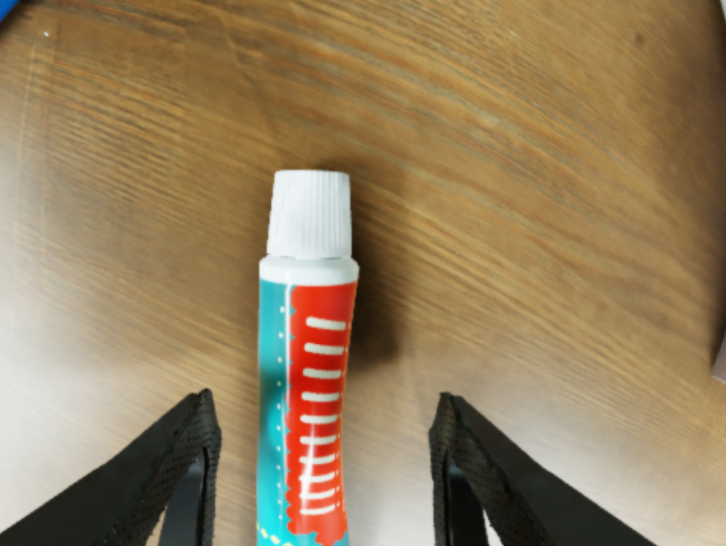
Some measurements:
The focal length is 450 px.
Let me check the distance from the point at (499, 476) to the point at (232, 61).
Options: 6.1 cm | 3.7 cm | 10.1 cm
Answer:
10.1 cm
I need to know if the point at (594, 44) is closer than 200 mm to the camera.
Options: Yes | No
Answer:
Yes
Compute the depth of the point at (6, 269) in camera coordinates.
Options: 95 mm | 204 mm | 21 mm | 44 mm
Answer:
95 mm
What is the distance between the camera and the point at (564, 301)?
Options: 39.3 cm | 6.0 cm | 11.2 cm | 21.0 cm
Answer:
11.2 cm
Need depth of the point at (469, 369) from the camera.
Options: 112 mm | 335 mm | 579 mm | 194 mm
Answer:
112 mm
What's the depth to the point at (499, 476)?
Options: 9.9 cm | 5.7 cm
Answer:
5.7 cm
